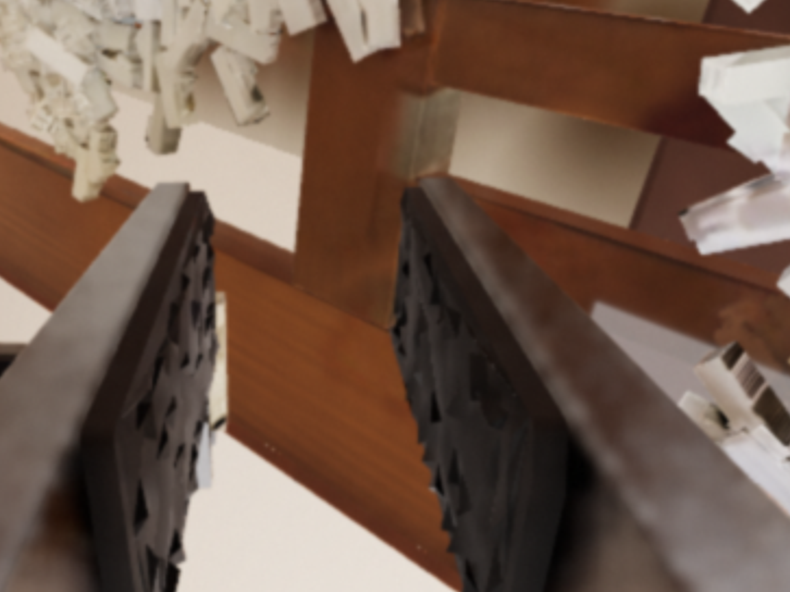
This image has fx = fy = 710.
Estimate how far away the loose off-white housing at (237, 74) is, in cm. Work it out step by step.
True size: about 2.9 cm
Edges: (226, 46), (257, 123)
Size in pixels = sqrt((257 - 226)^2 + (123 - 46)^2) = 83 px
Distance = focal length * true size / size in pixels = 710 * 2.9 / 83 = 24.8 cm
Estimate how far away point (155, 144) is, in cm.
30.1
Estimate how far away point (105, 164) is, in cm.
33.2
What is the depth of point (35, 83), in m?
0.35
